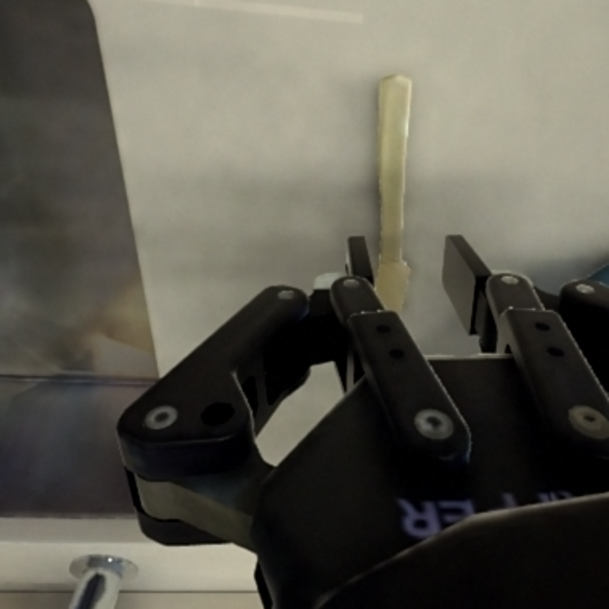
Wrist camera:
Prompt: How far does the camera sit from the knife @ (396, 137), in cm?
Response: about 15.7cm

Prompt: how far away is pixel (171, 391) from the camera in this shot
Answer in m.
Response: about 0.089m

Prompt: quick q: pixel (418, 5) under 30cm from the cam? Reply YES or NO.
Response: YES

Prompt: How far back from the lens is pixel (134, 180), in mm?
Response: about 177mm

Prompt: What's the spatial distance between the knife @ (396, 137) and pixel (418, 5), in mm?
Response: about 45mm

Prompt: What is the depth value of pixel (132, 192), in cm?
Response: about 18.1cm

